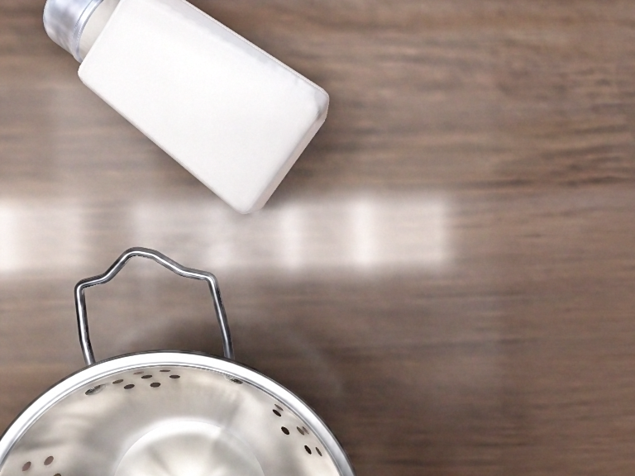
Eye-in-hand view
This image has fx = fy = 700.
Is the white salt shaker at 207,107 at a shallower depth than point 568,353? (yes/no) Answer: yes
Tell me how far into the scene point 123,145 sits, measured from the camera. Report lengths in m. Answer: approx. 0.202 meters
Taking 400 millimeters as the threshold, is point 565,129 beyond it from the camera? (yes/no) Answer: no
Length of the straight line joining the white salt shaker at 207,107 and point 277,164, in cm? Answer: approx. 2.2 centimeters
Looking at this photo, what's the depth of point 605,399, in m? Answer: approx. 0.207 meters
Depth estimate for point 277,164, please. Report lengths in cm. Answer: approx. 16.7 centimeters
